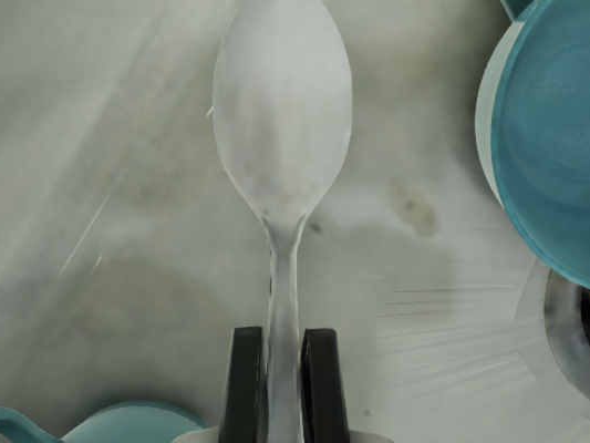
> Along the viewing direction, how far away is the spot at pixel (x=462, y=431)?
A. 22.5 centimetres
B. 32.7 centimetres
A
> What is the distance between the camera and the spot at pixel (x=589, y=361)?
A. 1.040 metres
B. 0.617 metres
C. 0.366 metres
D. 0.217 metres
D
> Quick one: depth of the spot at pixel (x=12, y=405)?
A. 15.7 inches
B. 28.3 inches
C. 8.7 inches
C
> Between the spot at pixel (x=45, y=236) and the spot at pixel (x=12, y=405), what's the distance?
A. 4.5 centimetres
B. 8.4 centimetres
B
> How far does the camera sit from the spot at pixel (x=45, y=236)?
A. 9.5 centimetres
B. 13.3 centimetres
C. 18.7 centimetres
C
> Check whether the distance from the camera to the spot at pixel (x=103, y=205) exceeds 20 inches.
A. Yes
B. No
B
